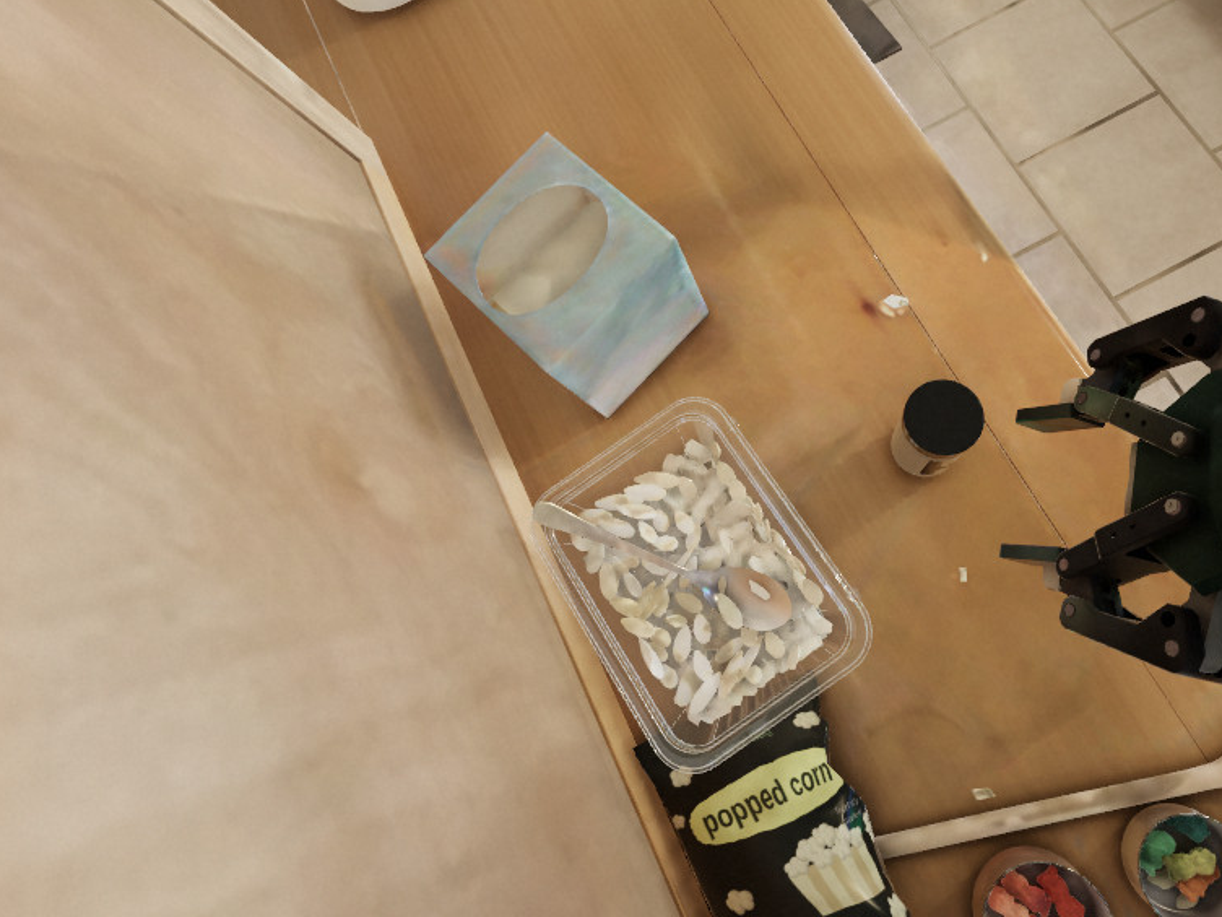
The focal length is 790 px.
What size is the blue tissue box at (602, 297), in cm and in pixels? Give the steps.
True size: about 16.3 cm
Opposite edges: (489, 190), (665, 357)
Apparent size = sqrt((665 - 489)^2 + (357 - 190)^2) = 243 px
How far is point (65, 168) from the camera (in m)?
0.296
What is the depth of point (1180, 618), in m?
0.276
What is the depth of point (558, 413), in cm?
57.8
